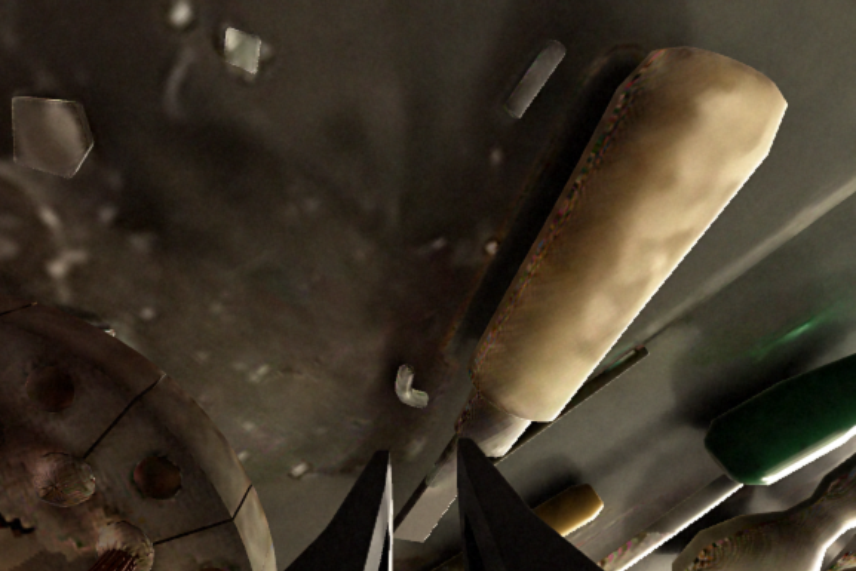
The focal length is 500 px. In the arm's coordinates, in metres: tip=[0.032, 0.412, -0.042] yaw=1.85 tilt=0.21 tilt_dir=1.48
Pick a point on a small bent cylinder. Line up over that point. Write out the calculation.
Small bent cylinder: at (402, 373)
Going straight down, the gripper lands at: (400, 389)
Error right in the image ≈ 0.001 m
Error up in the image ≈ 0.006 m
Image right, in the arm's axes = (cos(yaw), sin(yaw)) = (cos(1.85), sin(1.85)) = (-0.276, 0.961)
Image up, in the arm's axes = (-sin(yaw), cos(yaw)) = (-0.961, -0.276)
Move = error right × image right + error up × image up = 0.001 × (-0.276, 0.961) + 0.006 × (-0.961, -0.276) = (-0.006, -0.001) m
New position = tip + move = (0.032, 0.412) + (-0.006, -0.001) = (0.026, 0.411) m
Length of the move = √((-0.006)² + (-0.001)²) = 0.006 m
Lined up before the move (within 0.02 m)? 0.006 < 0.02, so yes
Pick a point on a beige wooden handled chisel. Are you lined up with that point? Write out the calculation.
Beige wooden handled chisel: at (721, 123)
Going straight down, the gripper lands at: (400, 389)
Error right in the image ≈ 0.055 m
Error up in the image ≈ 0.069 m
Image right, in the arm's axes = (cos(yaw), sin(yaw)) = (cos(1.85), sin(1.85)) = (-0.276, 0.961)
Image up, in the arm's axes = (-sin(yaw), cos(yaw)) = (-0.961, -0.276)
Move = error right × image right + error up × image up = 0.055 × (-0.276, 0.961) + 0.069 × (-0.961, -0.276) = (-0.081, 0.034) m
New position = tip + move = (0.032, 0.412) + (-0.081, 0.034) = (-0.049, 0.446) m
Length of the move = √((-0.081)² + 0.034²) = 0.088 m
Lined up (within 0.02 m)? 0.088 ≥ 0.02, so no
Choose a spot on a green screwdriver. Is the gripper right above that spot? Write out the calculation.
Green screwdriver: at (809, 407)
Going straight down, the gripper lands at: (400, 389)
Error right in the image ≈ 0.124 m
Error up in the image ≈ -0.022 m
Image right, in the arm's axes = (cos(yaw), sin(yaw)) = (cos(1.85), sin(1.85)) = (-0.276, 0.961)
Image up, in the arm's axes = (-sin(yaw), cos(yaw)) = (-0.961, -0.276)
Move = error right × image right + error up × image up = 0.124 × (-0.276, 0.961) + (-0.022) × (-0.961, -0.276) = (-0.013, 0.125) m
New position = tip + move = (0.032, 0.412) + (-0.013, 0.125) = (0.019, 0.537) m
Length of the move = √((-0.013)² + 0.125²) = 0.126 m
Lined up (within 0.02 m)? 0.126 ≥ 0.02, so no
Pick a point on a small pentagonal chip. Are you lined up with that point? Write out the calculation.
Small pentagonal chip: at (68, 134)
Going straight down, the gripper lands at: (400, 389)
Error right in the image ≈ -0.060 m
Error up in the image ≈ 0.073 m
Image right, in the arm's axes = (cos(yaw), sin(yaw)) = (cos(1.85), sin(1.85)) = (-0.276, 0.961)
Image up, in the arm's axes = (-sin(yaw), cos(yaw)) = (-0.961, -0.276)
Move = error right × image right + error up × image up = -0.060 × (-0.276, 0.961) + 0.073 × (-0.961, -0.276) = (-0.054, -0.078) m
New position = tip + move = (0.032, 0.412) + (-0.054, -0.078) = (-0.022, 0.334) m
Length of the move = √((-0.054)² + (-0.078)²) = 0.095 m
Lined up (within 0.02 m)? 0.095 ≥ 0.02, so no
